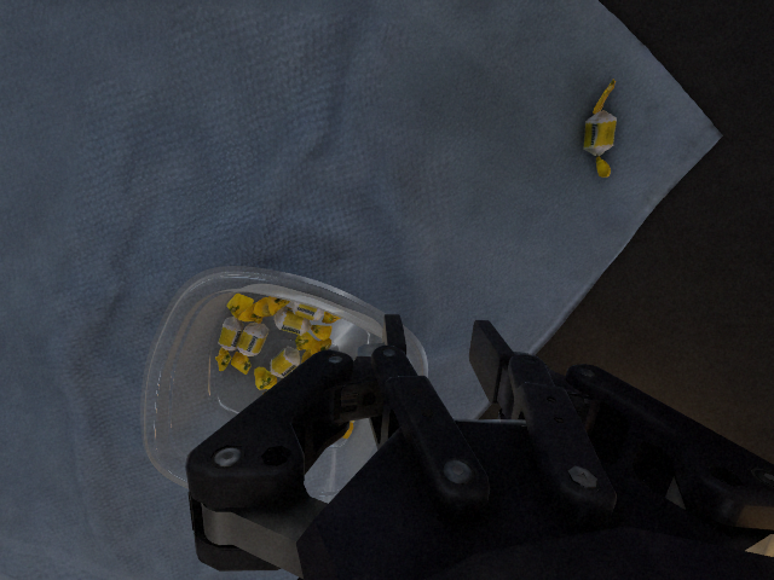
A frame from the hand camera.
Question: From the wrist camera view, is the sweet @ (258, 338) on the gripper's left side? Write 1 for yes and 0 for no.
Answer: 1

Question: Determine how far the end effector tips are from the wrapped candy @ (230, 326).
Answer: 15.7 centimeters

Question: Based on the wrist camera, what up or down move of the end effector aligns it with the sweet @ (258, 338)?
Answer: 4.0 centimeters down

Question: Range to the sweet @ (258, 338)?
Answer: 26.1 centimeters

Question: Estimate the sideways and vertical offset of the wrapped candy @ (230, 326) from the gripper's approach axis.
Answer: 13.1 centimeters left; 3.0 centimeters down

